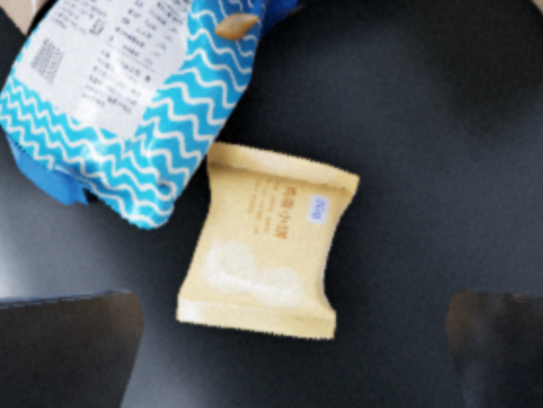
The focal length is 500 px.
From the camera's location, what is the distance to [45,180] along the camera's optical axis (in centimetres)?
22.2

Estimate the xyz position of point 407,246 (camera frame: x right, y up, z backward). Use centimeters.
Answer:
(6.2, -2.0, -22.2)

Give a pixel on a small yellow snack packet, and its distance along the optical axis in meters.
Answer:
(239, 268), 0.194 meters

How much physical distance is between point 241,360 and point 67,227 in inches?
4.05

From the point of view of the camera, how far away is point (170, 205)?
19.0cm

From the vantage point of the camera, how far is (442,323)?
0.713 ft

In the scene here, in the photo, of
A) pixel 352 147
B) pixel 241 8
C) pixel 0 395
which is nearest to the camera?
pixel 0 395

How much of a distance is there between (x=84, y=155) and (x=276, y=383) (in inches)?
5.11

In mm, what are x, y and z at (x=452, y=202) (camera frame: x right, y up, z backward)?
(85, 1, -224)

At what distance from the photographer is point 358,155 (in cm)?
22.7

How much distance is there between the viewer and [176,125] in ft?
0.572

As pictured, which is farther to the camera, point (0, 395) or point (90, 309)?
point (90, 309)

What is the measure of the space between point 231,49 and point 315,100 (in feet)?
0.192

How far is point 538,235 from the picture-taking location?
22.1 cm

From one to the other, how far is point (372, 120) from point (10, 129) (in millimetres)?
171

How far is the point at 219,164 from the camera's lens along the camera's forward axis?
0.215 metres

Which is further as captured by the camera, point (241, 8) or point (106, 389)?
point (241, 8)

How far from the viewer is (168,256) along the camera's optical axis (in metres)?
0.223
